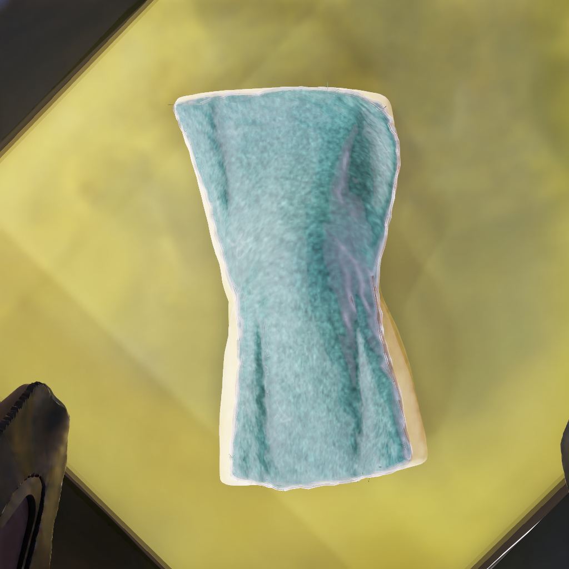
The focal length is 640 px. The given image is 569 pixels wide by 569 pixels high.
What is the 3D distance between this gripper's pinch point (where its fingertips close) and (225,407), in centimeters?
7.0

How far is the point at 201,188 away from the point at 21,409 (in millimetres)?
83

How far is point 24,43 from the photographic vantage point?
0.146 m

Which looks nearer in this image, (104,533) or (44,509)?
(44,509)

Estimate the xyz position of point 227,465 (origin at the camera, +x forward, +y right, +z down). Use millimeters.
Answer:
(158, -14, 45)

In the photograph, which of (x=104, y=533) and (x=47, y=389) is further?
(x=104, y=533)

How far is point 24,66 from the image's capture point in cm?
15.2

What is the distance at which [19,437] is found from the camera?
80 millimetres

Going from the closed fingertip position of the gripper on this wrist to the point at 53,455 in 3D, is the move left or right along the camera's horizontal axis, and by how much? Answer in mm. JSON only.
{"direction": "left", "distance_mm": 37}

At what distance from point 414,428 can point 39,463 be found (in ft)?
0.318

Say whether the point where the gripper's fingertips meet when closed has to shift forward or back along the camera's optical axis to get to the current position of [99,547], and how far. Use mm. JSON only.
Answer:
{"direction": "forward", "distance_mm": 65}

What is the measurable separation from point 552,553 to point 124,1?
6.87 inches

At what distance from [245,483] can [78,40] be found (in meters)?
0.119

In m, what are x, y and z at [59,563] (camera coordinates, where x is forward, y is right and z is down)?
(0.147, -0.052, 0.064)

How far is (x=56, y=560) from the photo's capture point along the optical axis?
0.147m

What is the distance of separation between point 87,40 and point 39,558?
0.412ft

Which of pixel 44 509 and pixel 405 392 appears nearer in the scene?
pixel 44 509

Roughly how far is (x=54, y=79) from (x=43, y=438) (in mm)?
109

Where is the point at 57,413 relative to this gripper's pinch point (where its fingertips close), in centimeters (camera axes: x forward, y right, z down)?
(-0.4, -3.7, -0.1)

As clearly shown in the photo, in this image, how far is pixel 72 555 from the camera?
152 mm

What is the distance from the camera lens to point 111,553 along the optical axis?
162mm

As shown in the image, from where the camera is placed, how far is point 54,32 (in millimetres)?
150

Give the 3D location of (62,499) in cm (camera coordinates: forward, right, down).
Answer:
(16.3, -5.7, 5.5)

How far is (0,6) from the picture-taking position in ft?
0.437

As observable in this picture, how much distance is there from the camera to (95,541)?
0.528 feet
